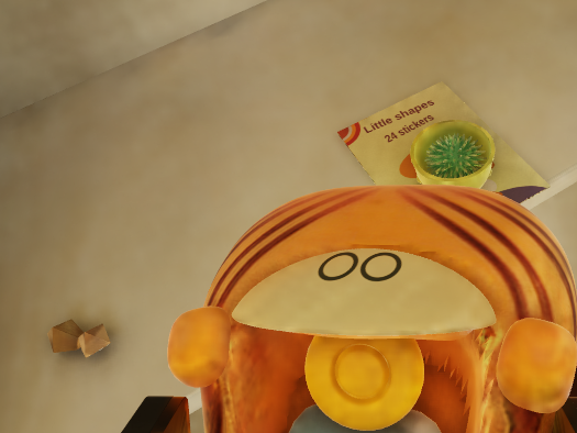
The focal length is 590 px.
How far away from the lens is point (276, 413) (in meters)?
0.121

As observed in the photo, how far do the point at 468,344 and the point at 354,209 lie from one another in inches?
1.45

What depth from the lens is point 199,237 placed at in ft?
1.501

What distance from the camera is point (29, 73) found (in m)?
0.601

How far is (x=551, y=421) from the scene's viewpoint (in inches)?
3.81

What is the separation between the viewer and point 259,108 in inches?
20.93

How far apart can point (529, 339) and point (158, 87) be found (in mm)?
544

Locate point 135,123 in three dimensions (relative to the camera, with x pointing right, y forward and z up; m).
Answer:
(-0.136, 0.562, 0.087)

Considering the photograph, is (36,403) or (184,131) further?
(184,131)

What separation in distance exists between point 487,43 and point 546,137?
0.424 ft

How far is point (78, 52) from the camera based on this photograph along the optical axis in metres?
0.604

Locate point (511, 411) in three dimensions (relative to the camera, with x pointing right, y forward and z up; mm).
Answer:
(36, 92, -32)

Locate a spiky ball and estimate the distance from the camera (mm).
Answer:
(447, 153), 405 mm

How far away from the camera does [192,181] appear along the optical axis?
0.496 m

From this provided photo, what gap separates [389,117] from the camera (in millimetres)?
479

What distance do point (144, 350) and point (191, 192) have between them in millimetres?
134
